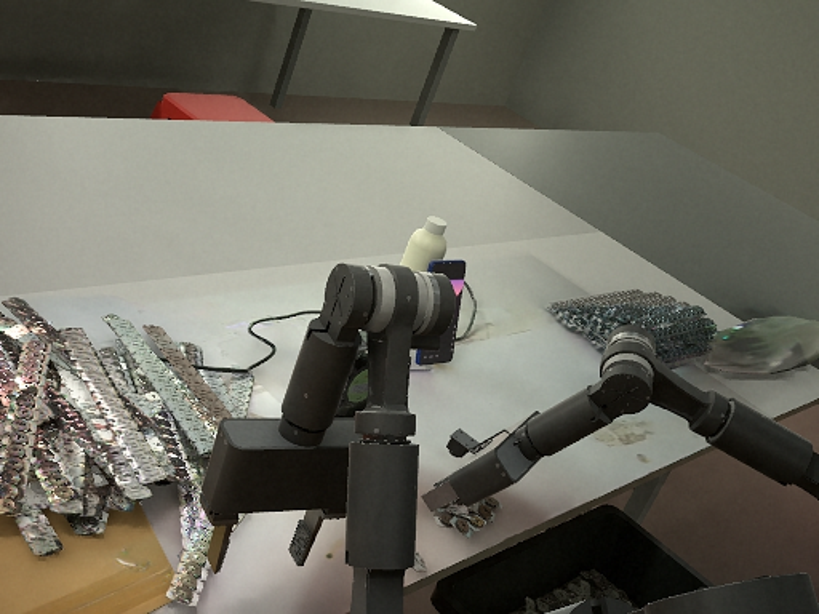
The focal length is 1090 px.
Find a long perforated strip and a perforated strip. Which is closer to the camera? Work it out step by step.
Long perforated strip: pixel (160, 381), depth ≈ 129.9 cm
Perforated strip: pixel (16, 454), depth ≈ 109.2 cm
Comparison: 109.2 < 129.9
Answer: perforated strip
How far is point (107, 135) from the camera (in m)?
2.029
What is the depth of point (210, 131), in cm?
223.3
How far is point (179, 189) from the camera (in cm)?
192.8
